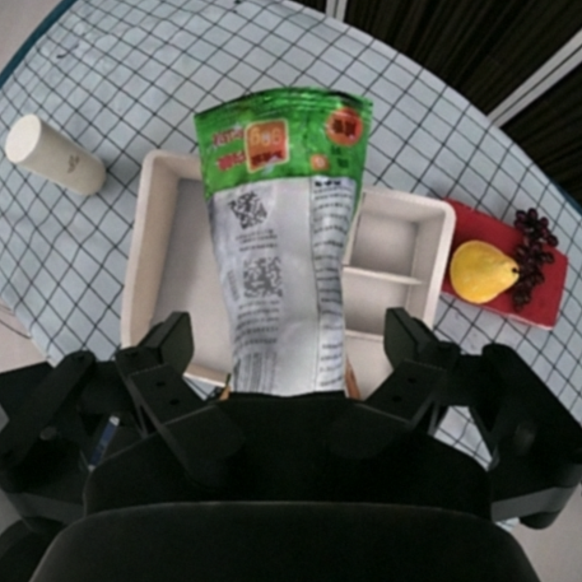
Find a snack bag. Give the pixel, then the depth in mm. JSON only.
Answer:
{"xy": [311, 139], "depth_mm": 175}

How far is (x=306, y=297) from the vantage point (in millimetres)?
169

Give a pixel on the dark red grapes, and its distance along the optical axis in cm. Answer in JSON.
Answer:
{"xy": [539, 257], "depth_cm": 36.5}

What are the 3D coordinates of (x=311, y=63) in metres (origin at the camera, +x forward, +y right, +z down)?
(0.447, 0.033, -0.350)

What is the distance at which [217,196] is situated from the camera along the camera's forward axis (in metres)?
0.185

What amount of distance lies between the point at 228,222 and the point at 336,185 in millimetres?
61

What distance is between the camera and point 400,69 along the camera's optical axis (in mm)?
445

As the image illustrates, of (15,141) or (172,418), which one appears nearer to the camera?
(172,418)

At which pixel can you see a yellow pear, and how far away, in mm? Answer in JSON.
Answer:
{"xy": [478, 265], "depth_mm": 338}

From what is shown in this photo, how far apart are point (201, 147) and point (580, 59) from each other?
70.3 cm

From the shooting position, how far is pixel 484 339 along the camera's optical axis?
45.1 cm

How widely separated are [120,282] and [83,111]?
1.008 feet

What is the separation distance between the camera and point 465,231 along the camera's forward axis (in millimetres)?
399

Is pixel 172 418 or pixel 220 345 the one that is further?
pixel 220 345

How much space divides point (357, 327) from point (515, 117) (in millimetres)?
799

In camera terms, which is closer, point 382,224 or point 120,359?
point 120,359

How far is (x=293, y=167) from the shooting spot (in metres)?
0.171

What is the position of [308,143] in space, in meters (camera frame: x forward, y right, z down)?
(0.175, 0.010, -0.080)

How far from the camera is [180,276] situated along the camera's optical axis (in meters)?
0.262

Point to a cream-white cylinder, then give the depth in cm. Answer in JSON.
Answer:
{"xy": [54, 157], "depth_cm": 32.3}

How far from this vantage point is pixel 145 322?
255 mm
